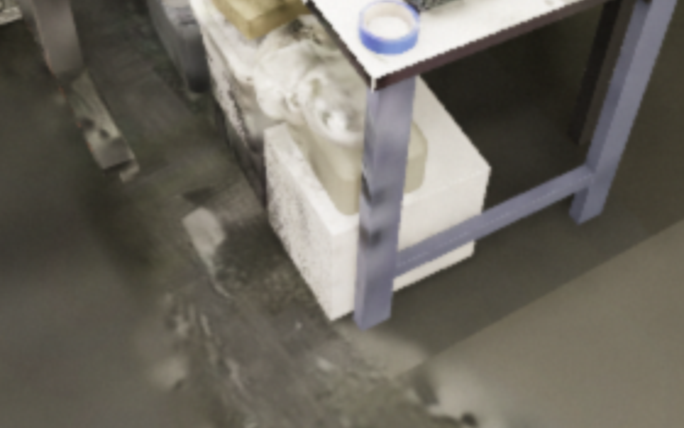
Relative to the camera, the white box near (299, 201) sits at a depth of 2.30 m.
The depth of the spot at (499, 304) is 2.48 m.
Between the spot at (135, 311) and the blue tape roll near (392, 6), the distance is 1.04 m.
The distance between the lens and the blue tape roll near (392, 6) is 1.75 m.
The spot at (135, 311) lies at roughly 2.46 m from the camera.
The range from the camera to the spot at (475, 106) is 2.84 m.
